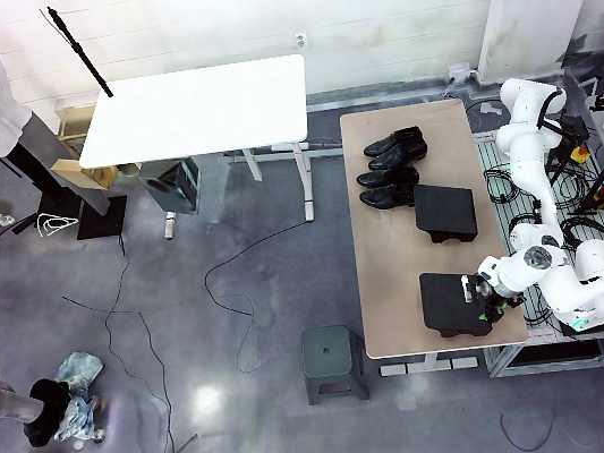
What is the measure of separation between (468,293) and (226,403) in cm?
178.7

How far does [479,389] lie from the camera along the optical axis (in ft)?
8.223

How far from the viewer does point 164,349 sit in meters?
2.919

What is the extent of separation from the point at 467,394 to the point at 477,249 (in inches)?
38.89

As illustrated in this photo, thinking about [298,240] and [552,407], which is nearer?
[552,407]

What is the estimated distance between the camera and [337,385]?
2643 mm

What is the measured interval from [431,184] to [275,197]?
140.5 cm

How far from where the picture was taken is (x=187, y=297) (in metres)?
3.059

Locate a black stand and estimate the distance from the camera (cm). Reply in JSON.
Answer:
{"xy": [454, 212], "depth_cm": 193.8}

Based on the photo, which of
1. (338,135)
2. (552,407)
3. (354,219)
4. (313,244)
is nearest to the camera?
(354,219)

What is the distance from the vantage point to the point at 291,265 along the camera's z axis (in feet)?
9.973

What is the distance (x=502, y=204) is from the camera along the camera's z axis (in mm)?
2166

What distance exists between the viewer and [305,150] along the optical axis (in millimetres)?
3459

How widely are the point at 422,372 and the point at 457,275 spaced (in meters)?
0.983

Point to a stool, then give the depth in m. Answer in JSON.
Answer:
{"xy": [318, 361], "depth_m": 2.270}

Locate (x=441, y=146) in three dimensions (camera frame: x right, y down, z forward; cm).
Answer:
(64.1, -36.8, 220.1)

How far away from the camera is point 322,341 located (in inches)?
91.08

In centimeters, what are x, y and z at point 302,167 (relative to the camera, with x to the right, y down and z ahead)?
(0.1, -37.4, 304.8)

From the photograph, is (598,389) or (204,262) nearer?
(598,389)
